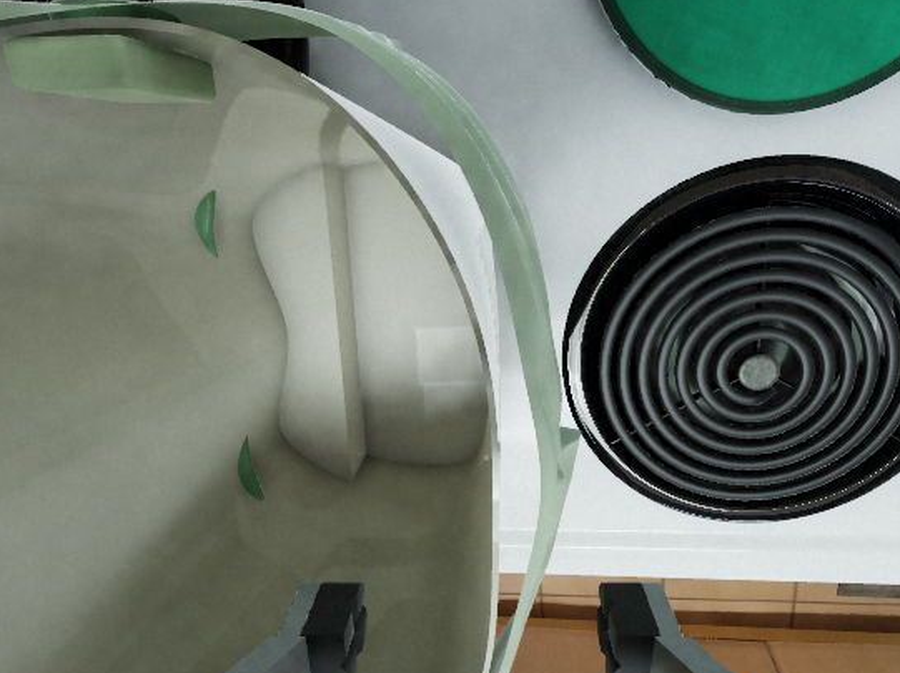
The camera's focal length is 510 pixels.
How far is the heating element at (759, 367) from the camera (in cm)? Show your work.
Physical span ≈ 19.3 cm
Edge pixels: (738, 500), (785, 206)
Apparent span = √((785 − 738)² + (500 − 206)²) = 298 px
Depth = focal length × physical span ÷ apparent span = 510 × 19.3 ÷ 298 = 33.0 cm
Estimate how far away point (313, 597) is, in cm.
11.9
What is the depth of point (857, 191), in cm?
28.2
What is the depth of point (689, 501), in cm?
35.5
